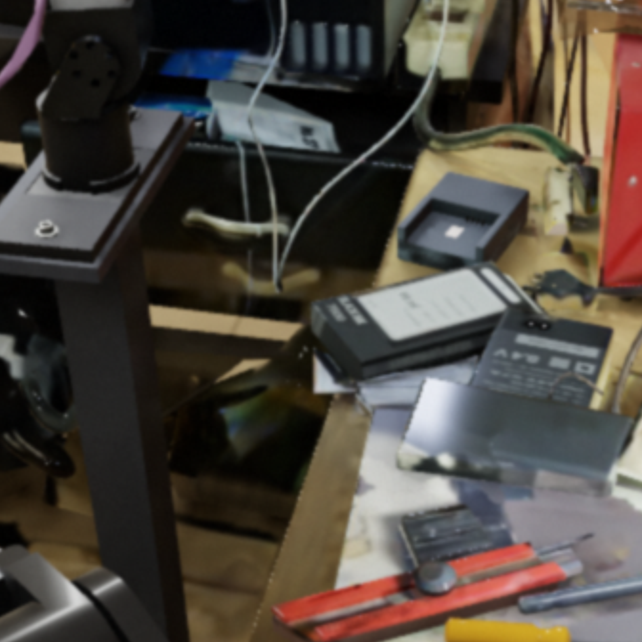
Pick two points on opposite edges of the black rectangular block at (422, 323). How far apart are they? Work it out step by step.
Real span: about 14.3 cm
Opposite edges: (325, 346), (532, 298)
Apparent span = sqrt((532 - 325)^2 + (346 - 298)^2) = 212 px
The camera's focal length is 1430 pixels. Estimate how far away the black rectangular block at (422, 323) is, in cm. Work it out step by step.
Depth = focal length * real span / apparent span = 1430 * 14.3 / 212 = 96.5 cm
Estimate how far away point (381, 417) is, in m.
0.802
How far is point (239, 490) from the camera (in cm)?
171.3
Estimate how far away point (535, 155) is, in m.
1.143
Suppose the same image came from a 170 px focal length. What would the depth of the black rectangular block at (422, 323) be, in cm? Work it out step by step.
Depth = focal length * real span / apparent span = 170 * 14.3 / 212 = 11.5 cm
